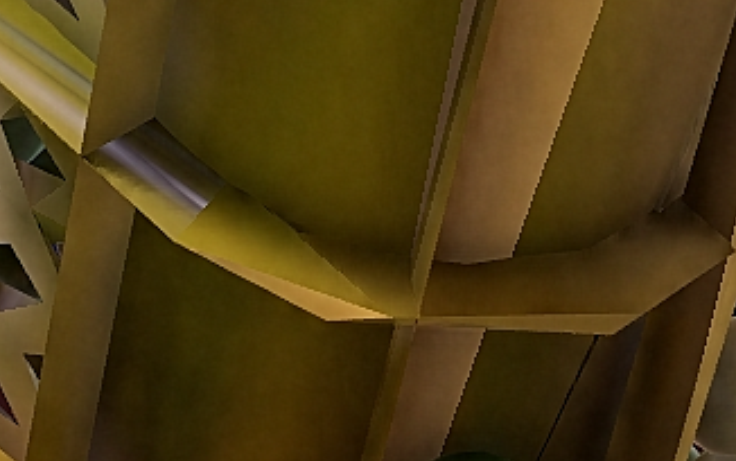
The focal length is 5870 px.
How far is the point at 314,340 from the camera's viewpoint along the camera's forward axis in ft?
2.270

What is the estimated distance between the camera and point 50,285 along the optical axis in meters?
0.719

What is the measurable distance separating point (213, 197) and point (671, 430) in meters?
0.069

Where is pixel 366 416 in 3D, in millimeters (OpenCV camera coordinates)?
(0, 22, 699)

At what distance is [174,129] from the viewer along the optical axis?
26.95 inches

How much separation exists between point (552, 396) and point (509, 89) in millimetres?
58

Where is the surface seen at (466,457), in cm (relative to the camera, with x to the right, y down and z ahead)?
(1.2, 2.7, 70.1)

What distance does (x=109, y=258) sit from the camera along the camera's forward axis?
2.298 ft

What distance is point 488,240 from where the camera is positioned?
2.224 ft

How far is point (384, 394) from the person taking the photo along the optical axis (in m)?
0.688

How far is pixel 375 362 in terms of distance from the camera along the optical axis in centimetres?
69.2

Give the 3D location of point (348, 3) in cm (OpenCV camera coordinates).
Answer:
(-0.2, -2.5, 65.5)

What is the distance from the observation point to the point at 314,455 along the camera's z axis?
70.5 cm

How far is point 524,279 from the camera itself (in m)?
0.679
